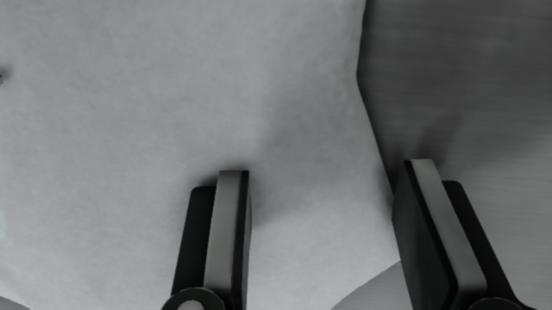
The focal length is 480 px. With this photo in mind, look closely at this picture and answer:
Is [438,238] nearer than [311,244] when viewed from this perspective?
Yes

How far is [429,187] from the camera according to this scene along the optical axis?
10.8 centimetres

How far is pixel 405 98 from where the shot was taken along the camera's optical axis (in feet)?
0.370

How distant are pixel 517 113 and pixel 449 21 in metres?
0.032

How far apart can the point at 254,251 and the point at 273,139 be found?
0.126 feet

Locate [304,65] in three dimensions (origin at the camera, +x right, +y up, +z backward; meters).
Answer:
(0.006, 0.018, -0.097)

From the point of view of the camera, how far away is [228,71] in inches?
3.83

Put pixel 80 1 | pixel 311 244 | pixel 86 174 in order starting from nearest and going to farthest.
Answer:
pixel 80 1 < pixel 86 174 < pixel 311 244

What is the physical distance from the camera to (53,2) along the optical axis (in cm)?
9.0

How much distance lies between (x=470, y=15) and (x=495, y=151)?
0.040 m

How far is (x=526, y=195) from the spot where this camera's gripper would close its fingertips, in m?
0.059

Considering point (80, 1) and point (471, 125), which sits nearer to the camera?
point (80, 1)

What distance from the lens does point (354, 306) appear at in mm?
171

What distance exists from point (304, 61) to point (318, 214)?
0.146 feet

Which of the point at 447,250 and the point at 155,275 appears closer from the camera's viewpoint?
the point at 447,250

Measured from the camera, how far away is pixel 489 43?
10.3cm

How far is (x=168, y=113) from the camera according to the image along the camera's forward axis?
0.103 m

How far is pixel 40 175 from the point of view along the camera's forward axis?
110mm

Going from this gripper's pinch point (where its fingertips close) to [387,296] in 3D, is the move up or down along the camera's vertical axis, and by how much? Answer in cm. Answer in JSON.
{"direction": "down", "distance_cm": 4.2}

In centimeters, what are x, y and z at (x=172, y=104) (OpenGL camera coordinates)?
(-2.2, 1.1, -10.2)

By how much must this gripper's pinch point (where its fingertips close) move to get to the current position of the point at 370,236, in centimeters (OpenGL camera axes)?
(1.4, -1.5, -0.6)

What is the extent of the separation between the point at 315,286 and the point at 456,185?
53 mm

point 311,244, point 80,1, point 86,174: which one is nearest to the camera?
point 80,1

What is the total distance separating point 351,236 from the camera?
0.130 meters

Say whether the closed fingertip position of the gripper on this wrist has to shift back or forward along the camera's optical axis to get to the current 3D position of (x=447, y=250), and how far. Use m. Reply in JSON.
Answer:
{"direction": "back", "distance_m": 0.030}

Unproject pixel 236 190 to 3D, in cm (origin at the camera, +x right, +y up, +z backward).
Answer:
(-0.9, -0.8, -10.8)

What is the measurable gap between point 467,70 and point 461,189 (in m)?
0.028
